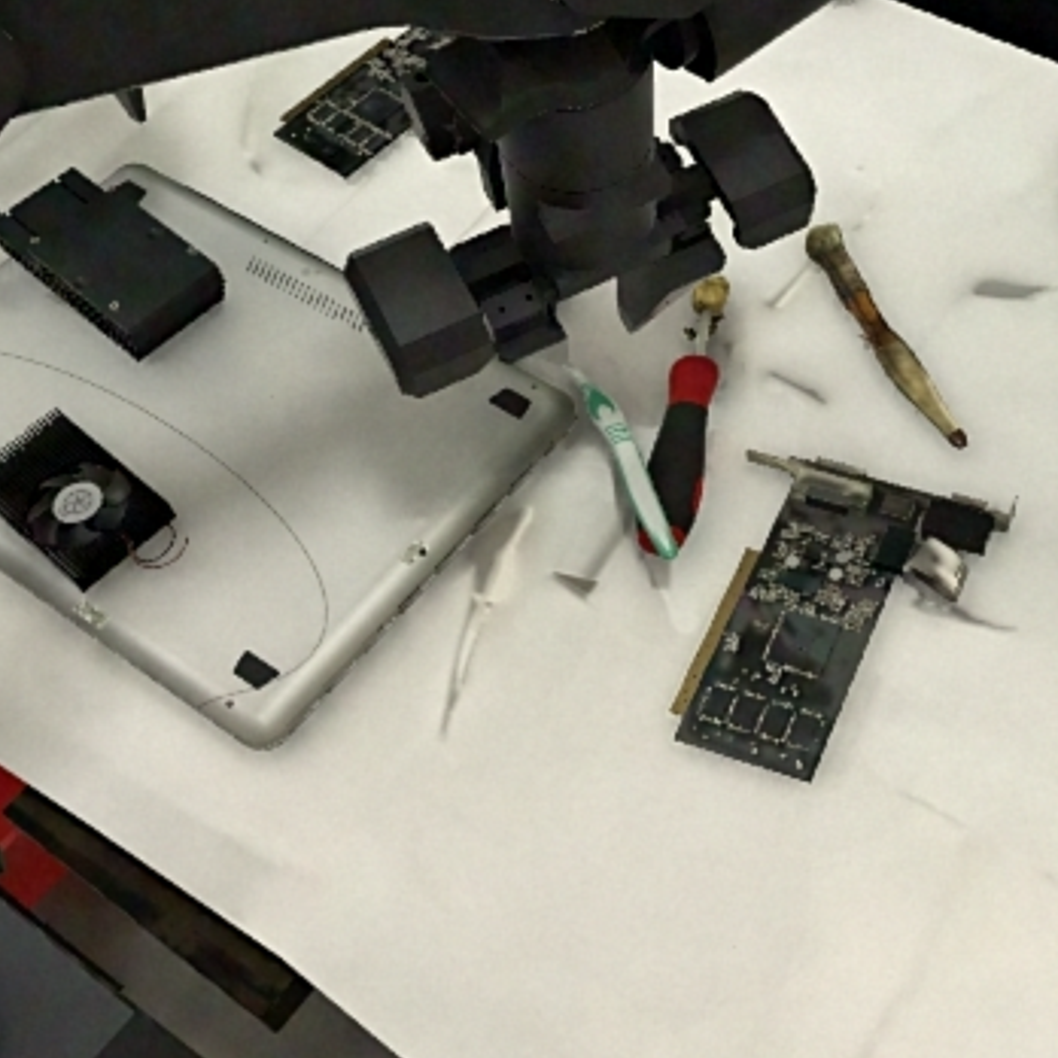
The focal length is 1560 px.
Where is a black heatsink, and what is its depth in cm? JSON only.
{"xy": [25, 475], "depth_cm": 74.9}
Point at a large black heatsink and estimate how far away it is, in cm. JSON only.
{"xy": [68, 235], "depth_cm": 80.5}
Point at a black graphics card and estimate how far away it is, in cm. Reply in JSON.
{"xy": [825, 524], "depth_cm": 73.9}
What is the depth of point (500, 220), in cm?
86.7
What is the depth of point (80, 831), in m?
0.708
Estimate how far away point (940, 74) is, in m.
0.911
